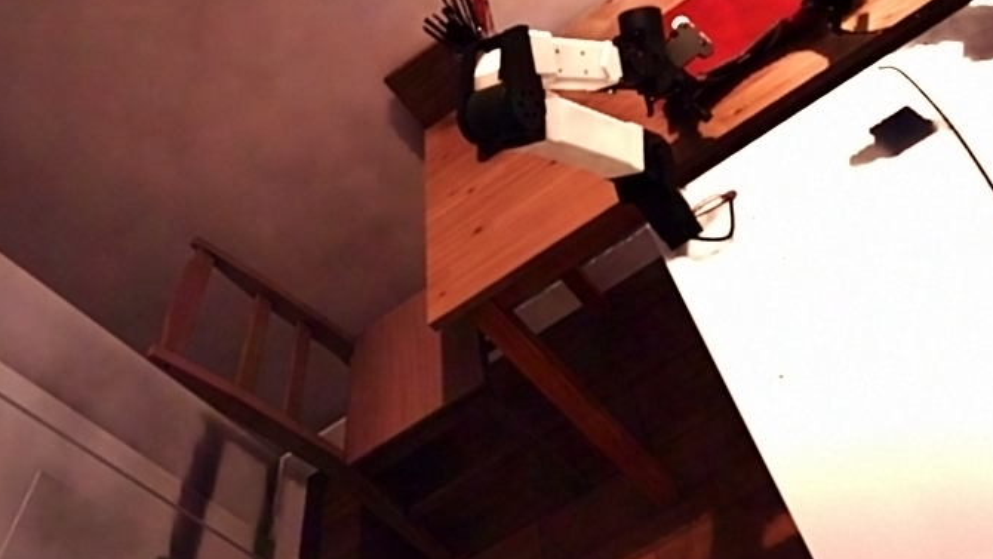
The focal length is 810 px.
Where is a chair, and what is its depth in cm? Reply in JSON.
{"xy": [389, 366], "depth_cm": 191.0}
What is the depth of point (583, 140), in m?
0.951
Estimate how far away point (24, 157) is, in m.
1.937
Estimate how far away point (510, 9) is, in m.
1.911
